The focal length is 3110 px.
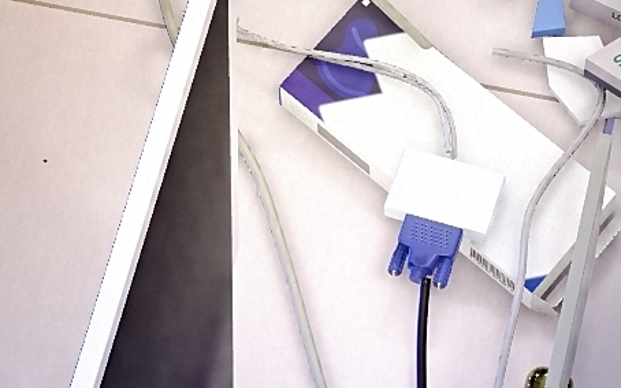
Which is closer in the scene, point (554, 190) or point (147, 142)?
point (147, 142)

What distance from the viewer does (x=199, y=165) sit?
1.218 m

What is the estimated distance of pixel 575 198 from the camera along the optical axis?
5.500 ft

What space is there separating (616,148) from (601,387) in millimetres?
144

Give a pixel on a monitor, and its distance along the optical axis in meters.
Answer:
[137,373], 1.179 meters

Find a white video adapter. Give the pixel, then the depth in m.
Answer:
(461, 193), 1.664 m

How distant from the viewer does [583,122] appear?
1716mm

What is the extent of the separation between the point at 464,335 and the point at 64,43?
0.938ft

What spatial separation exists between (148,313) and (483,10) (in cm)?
61.2

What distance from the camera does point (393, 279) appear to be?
1680 millimetres

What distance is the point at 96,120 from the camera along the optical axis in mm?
1727

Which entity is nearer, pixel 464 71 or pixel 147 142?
pixel 147 142

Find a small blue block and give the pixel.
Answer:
(549, 23)

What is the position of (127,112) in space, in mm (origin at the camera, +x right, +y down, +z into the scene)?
(-101, -45, 1729)

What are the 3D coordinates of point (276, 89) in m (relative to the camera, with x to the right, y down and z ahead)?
(-0.019, -0.058, 1.734)

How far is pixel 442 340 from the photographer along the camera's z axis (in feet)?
5.456

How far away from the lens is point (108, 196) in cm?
170.6

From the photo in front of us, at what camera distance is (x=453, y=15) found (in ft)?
5.752

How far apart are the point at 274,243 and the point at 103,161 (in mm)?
107
